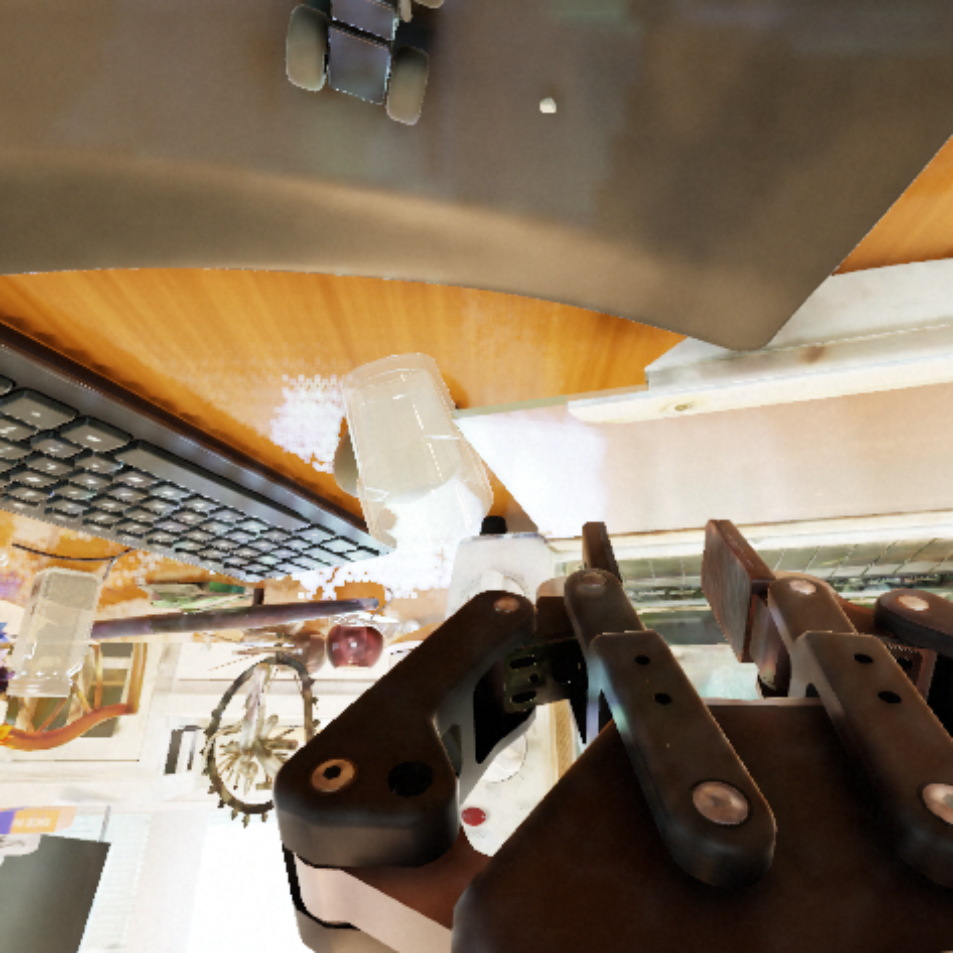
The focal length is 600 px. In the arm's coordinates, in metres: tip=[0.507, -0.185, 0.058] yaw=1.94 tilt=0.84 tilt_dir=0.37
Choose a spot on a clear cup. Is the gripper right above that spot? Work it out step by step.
Clear cup: at (440, 474)
Spot straight below the gripper: (628, 302)
Gap right in the image ≈ -0.066 m
Gap up in the image ≈ -0.033 m
Image right, in the arm's axes = (cos(yaw), sin(yaw)) = (cos(1.94), sin(1.94)) = (-0.361, 0.933)
Image up, in the arm's axes = (-sin(yaw), cos(yaw)) = (-0.933, -0.361)
Move = gap right · image right + gap up · image up = -0.066 · (-0.361, 0.933) + (-0.033) · (-0.933, -0.361) = (0.055, -0.050) m
New position = tip + move = (0.507, -0.185) + (0.055, -0.050) = (0.562, -0.235) m
Length of the move = √(0.055² + (-0.050)²) = 0.074 m
Lined up (within 0.02 m)? 0.074 ≥ 0.02, so no
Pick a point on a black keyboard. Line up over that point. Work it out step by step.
Black keyboard: at (7, 410)
Spot straight below the gripper: (628, 302)
Gap right in the image ≈ -0.236 m
Gap up in the image ≈ -0.031 m
Image right, in the arm's axes = (cos(yaw), sin(yaw)) = (cos(1.94), sin(1.94)) = (-0.361, 0.933)
Image up, in the arm's axes = (-sin(yaw), cos(yaw)) = (-0.933, -0.361)
Move = gap right · image right + gap up · image up = -0.236 · (-0.361, 0.933) + (-0.031) · (-0.933, -0.361) = (0.114, -0.209) m
New position = tip + move = (0.507, -0.185) + (0.114, -0.209) = (0.621, -0.394) m
Length of the move = √(0.114² + (-0.209)²) = 0.238 m
Lined up to begin with (within 0.02 m)? 0.238 ≥ 0.02, so no
